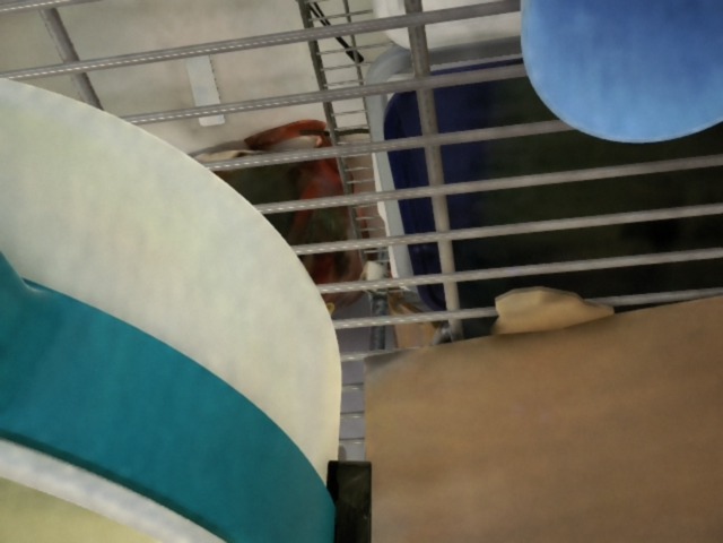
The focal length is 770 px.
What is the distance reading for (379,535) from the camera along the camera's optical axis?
0.896 ft

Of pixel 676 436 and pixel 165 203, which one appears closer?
pixel 165 203

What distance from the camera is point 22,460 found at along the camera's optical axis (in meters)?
0.07

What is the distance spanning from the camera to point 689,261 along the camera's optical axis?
0.60 meters

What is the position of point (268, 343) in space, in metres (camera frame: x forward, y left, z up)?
(0.104, 0.013, -0.010)

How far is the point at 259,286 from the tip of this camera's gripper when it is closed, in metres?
0.04

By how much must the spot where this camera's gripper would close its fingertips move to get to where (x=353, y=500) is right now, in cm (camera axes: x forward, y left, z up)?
(-1.3, -0.5, 0.2)

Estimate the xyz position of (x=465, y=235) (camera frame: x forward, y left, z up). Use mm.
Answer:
(265, -36, 12)

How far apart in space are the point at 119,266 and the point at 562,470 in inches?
8.36

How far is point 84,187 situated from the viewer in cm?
9.5

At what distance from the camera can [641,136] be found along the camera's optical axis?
0.489 ft

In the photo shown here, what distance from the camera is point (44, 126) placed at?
99 millimetres

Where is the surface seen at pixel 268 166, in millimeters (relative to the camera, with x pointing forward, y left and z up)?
(1040, 126, 141)

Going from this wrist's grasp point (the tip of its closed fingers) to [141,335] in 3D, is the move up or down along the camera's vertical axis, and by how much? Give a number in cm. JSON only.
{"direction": "up", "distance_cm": 2.8}

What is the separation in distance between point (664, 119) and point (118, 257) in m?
0.11

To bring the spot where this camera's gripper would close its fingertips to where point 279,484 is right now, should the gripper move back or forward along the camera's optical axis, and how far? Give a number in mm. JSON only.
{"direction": "back", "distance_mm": 31}

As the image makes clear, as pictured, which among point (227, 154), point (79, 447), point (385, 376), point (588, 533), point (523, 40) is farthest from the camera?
point (227, 154)

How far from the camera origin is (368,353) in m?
0.31

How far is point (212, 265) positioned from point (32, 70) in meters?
0.16

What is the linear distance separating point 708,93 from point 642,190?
496 millimetres

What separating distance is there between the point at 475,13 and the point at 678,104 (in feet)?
0.25

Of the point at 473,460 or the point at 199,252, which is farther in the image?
the point at 473,460

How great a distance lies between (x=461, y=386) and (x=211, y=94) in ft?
2.77

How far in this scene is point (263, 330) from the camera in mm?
104

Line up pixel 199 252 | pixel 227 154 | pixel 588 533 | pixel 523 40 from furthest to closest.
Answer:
pixel 227 154
pixel 588 533
pixel 523 40
pixel 199 252

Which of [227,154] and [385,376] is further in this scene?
[227,154]

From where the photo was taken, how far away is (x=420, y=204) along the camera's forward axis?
2.427ft
